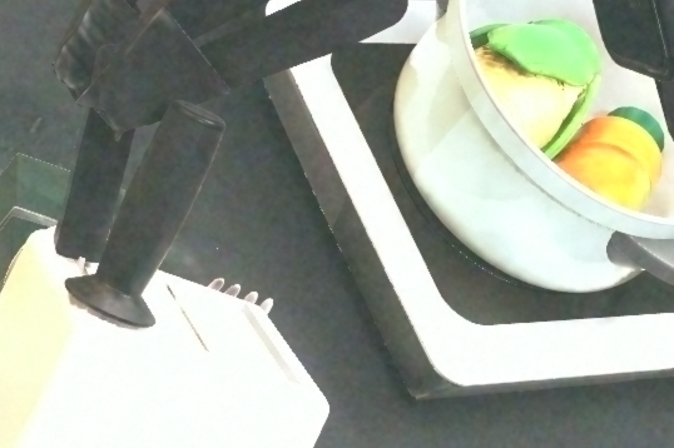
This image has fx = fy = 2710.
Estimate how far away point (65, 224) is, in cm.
68.5
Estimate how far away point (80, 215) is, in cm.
68.5
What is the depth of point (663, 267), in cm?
86.1
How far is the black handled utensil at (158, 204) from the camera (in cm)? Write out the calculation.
Real size ≈ 5.5 cm
Edges: (103, 315), (206, 110)
Apparent size = sqrt((206 - 103)^2 + (315 - 110)^2) = 229 px
Depth = focal length * real size / apparent size = 2710 * 5.5 / 229 = 65.1 cm
